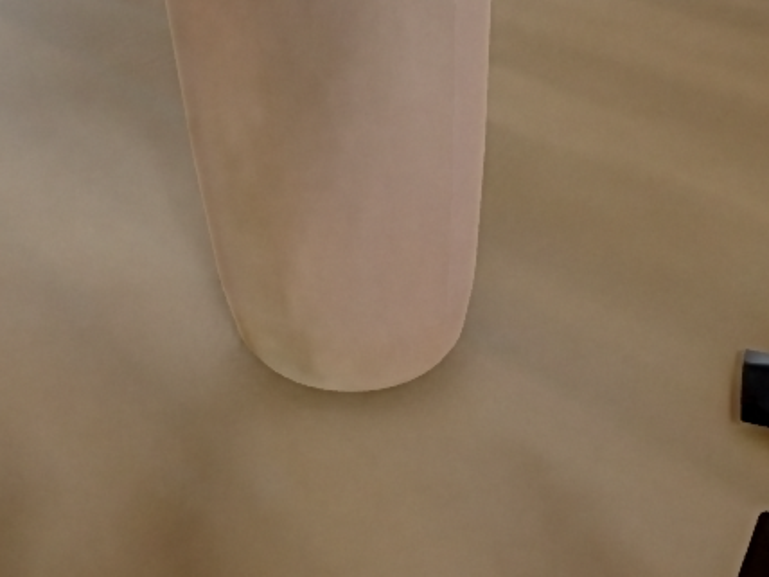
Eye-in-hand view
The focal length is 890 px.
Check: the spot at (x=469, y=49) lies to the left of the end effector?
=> no
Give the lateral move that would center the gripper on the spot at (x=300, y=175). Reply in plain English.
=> Best guess: 1.0 cm to the left.
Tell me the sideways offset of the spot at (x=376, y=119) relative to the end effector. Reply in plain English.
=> 0.3 cm to the right or so.
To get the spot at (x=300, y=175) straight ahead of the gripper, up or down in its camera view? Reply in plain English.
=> Go up.
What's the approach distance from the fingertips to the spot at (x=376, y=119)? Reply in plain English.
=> Estimated 6.0 cm.
